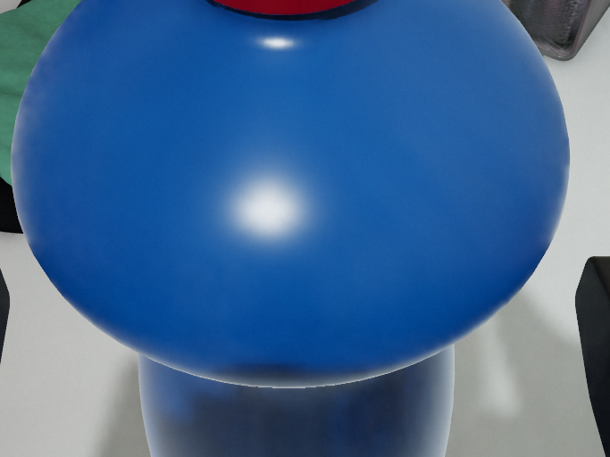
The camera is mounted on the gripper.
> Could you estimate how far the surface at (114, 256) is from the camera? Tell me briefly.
It's 3.7 inches away.
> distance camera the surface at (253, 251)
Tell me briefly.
Looks like 3.5 inches.
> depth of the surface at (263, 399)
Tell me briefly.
5.1 inches from the camera.
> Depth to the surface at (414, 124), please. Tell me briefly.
I'd estimate 3.7 inches.
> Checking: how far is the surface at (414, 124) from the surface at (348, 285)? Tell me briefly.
I get 0.7 inches.
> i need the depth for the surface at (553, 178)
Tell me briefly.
The depth is 4.1 inches.
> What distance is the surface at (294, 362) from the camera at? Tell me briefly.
About 3.7 inches.
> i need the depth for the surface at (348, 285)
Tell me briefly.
Around 3.6 inches.
